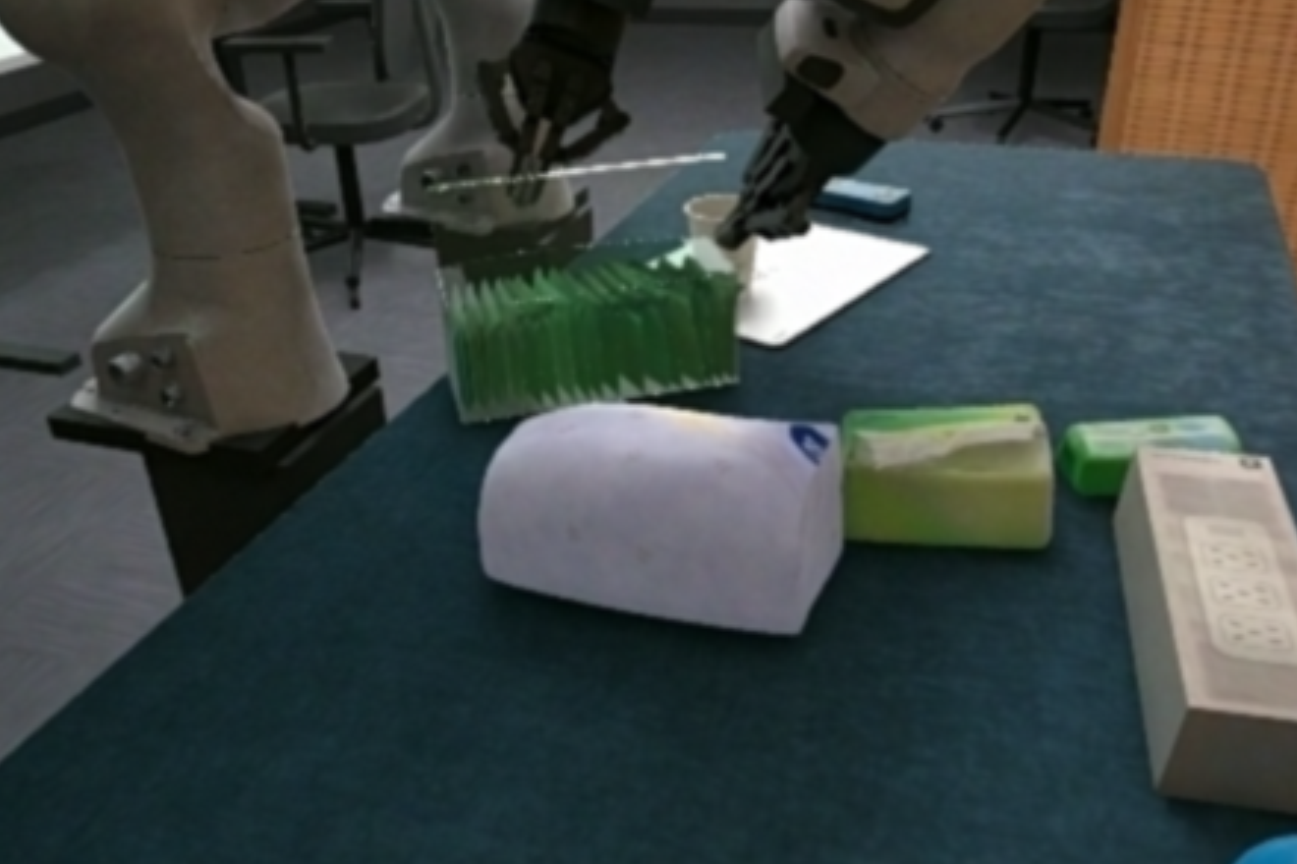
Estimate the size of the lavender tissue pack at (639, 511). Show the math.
True size ≈ 22.2 cm
Edge pixels: (480, 494), (842, 533)
Size in the image = √((842 − 480)² + (533 − 494)²) = 364 px
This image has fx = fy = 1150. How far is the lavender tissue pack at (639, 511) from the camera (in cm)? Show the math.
Depth = focal length × true size ÷ size in the image = 1150 × 22.2 ÷ 364 = 70.1 cm
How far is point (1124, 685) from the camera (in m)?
0.628
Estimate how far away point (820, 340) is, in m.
1.027
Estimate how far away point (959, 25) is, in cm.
76.2
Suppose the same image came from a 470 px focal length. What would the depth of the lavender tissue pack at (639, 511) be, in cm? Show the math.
Depth = focal length × true size ÷ size in the image = 470 × 22.2 ÷ 364 = 28.7 cm
